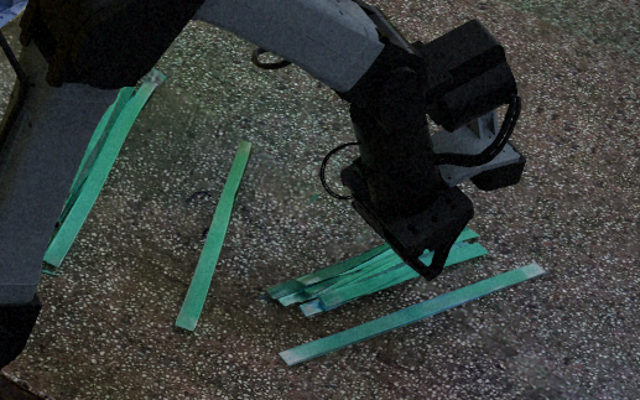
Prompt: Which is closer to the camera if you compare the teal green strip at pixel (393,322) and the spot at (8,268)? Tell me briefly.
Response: The spot at (8,268), it seems.

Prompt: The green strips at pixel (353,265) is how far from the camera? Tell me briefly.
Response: It's roughly 1.9 m from the lens.

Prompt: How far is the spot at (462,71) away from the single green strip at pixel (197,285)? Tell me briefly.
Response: Best guess: 0.3 m.

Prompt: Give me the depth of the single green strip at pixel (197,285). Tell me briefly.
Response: The depth is 1.8 m.

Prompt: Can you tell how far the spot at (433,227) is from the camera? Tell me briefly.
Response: Its depth is about 1.7 m.

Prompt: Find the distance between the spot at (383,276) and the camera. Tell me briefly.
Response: 1.9 m from the camera.

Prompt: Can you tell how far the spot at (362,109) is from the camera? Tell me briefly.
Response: Estimated at 1.6 m.

